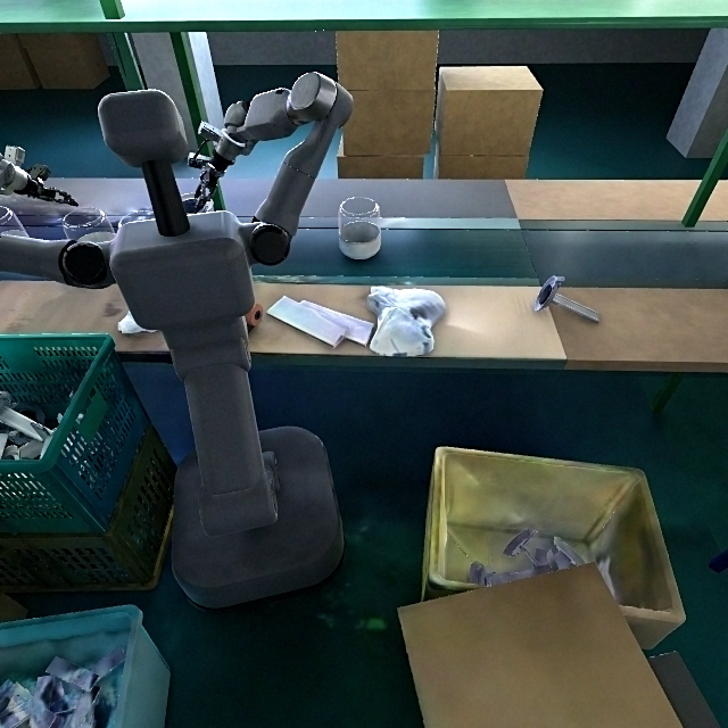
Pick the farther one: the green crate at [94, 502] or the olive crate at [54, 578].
olive crate
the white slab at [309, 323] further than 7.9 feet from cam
nope
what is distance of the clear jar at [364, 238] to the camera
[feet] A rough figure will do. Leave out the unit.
6
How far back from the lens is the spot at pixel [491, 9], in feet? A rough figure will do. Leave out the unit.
4
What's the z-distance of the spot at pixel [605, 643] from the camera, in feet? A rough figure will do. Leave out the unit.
4
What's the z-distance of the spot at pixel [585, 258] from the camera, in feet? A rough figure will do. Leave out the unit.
6
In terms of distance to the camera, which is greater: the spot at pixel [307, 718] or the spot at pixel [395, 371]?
spot at pixel [395, 371]
